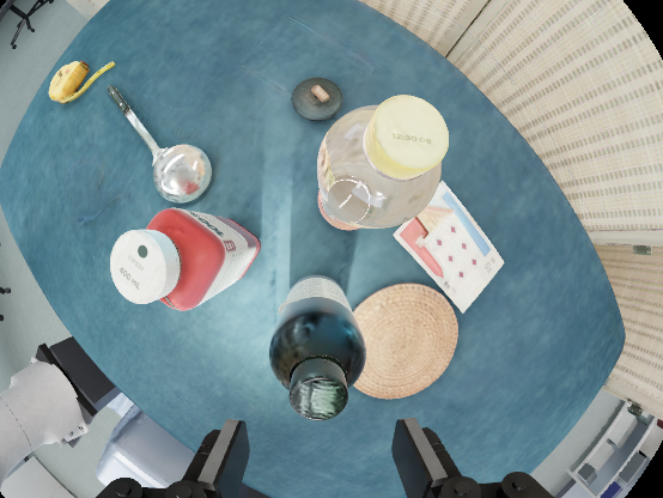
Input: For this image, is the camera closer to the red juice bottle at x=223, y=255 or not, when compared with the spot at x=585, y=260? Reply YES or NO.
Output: YES
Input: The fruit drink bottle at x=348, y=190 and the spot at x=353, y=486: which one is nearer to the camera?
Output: The fruit drink bottle at x=348, y=190.
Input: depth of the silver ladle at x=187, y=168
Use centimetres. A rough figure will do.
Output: I'd say 26 cm.
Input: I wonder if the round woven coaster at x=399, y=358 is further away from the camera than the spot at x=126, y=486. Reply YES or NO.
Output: YES
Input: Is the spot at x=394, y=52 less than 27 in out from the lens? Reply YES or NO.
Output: YES
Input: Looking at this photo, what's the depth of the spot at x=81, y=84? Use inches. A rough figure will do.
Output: Roughly 10 in from the viewpoint.
